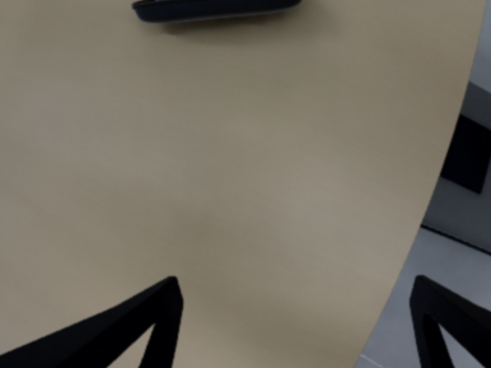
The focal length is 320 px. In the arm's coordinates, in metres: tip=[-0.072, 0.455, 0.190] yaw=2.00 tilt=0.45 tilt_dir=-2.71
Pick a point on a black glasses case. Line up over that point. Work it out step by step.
Black glasses case: pixel (162, 14)
Spot straight below the gripper: (298, 239)
Offset right in the image ~ -0.115 m
Offset up in the image ~ 0.201 m
Image right, in the arm's axes = (cos(yaw), sin(yaw)) = (cos(2.00), sin(2.00)) = (-0.416, 0.909)
Image up, in the arm's axes = (-sin(yaw), cos(yaw)) = (-0.909, -0.416)
Move = offset right * image right + offset up * image up = -0.115 * (-0.416, 0.909) + 0.201 * (-0.909, -0.416) = (-0.135, -0.188) m
New position = tip + move = (-0.072, 0.455) + (-0.135, -0.188) = (-0.207, 0.267) m
Distance to move = sqrt((-0.135)**2 + (-0.188)**2) = 0.231 m
Lined up to begin with (within 0.02 m)? 0.231 >= 0.02, so no
